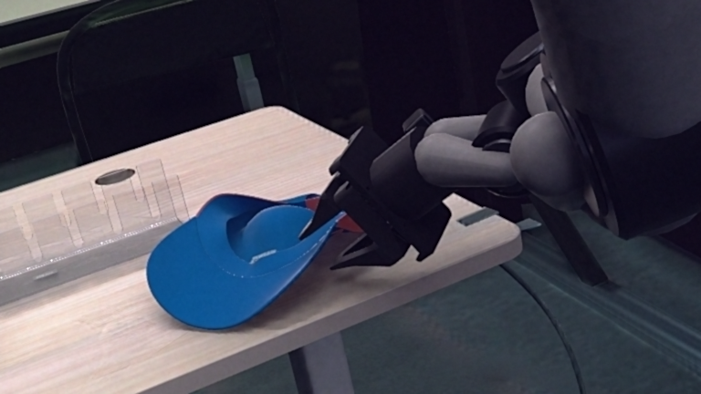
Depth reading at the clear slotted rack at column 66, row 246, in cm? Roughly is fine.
about 95 centimeters
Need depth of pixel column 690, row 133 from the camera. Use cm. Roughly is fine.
about 38 centimeters
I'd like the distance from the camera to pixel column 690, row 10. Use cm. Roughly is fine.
about 33 centimeters
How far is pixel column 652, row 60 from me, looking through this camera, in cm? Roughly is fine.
about 34 centimeters
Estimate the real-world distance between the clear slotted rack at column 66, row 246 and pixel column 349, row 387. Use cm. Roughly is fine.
about 38 centimeters
